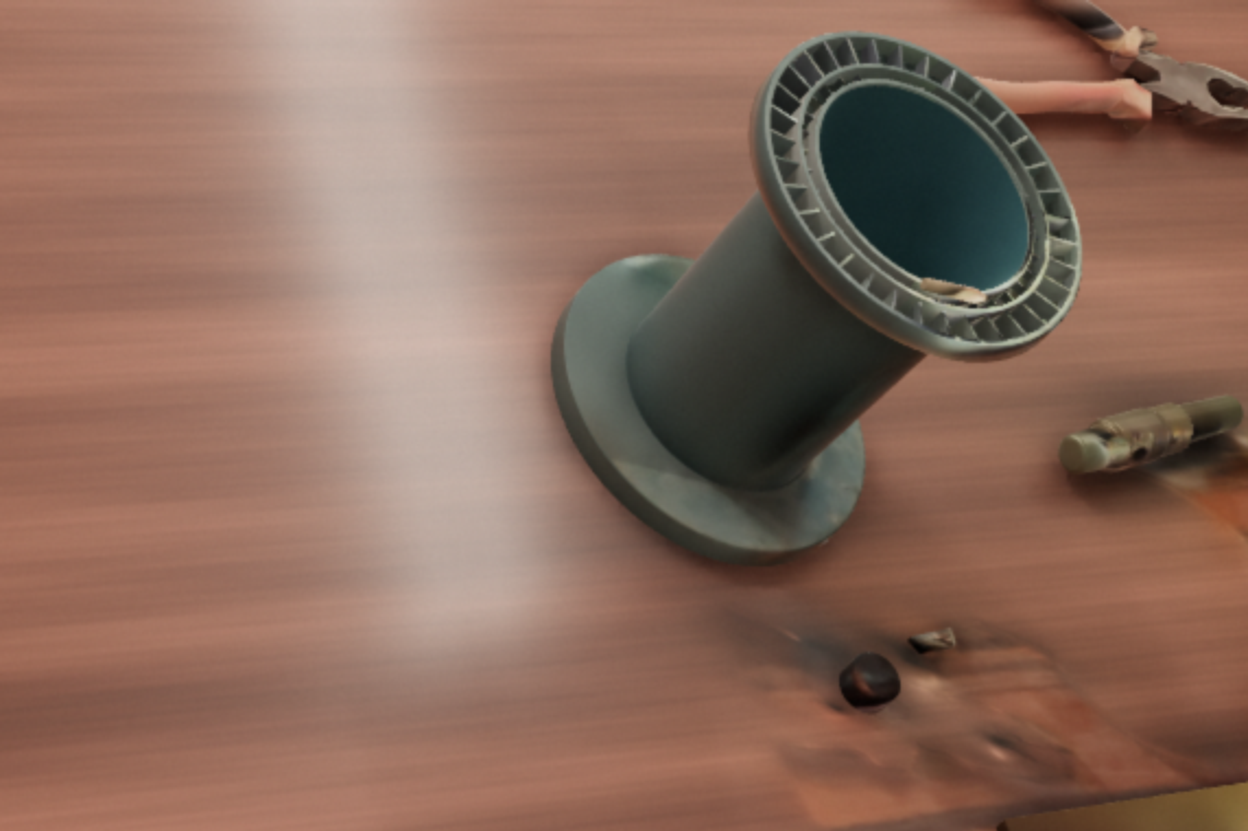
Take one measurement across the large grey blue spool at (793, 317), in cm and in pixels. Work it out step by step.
Physical span ≈ 23.1 cm
Edges: (614, 497), (1006, 105)
Apparent span = sqrt((1006 - 614)^2 + (497 - 105)^2) = 554 px
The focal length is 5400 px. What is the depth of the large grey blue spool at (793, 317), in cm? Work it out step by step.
Depth = focal length * physical span / apparent span = 5400 * 23.1 / 554 = 225.2 cm
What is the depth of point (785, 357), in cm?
220.7
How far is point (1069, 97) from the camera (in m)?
2.545
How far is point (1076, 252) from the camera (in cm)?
222.3
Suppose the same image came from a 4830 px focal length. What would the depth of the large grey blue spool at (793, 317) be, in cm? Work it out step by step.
Depth = focal length * physical span / apparent span = 4830 * 23.1 / 554 = 201.4 cm
